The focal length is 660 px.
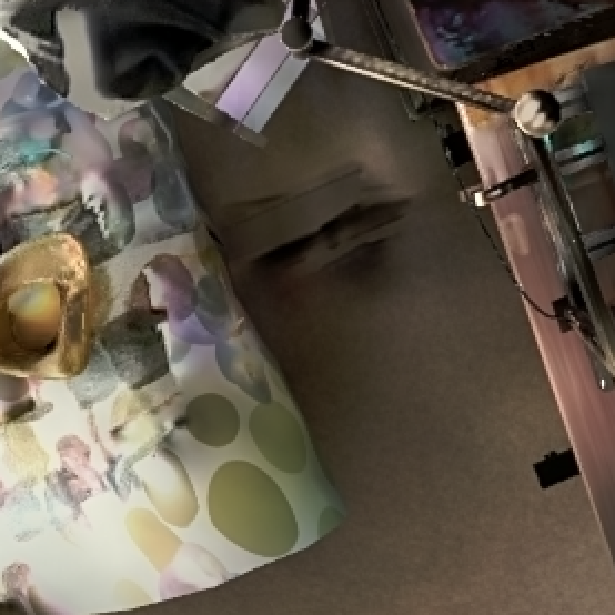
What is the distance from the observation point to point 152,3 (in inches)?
25.28

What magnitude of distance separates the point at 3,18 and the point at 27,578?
4.466 ft

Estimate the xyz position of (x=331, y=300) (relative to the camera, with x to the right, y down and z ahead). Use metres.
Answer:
(0.061, -0.017, 1.659)

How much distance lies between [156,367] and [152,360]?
16mm

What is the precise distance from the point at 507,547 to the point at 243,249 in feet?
3.608

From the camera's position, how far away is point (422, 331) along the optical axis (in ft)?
5.423

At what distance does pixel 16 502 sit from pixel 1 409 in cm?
22.1

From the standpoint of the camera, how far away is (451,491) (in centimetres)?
173.2

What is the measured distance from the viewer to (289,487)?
4.570 feet

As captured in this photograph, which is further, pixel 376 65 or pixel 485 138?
pixel 485 138

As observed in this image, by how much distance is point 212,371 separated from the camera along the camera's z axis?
1.331 m

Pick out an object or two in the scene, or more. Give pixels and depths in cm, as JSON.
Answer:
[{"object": "hat", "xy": [41, 336], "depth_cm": 131.8}]

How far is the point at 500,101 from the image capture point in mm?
552

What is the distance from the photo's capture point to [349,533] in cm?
178.2

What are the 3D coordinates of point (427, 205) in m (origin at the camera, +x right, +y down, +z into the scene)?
(0.295, -0.252, 1.591)

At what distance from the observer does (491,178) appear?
2.733ft
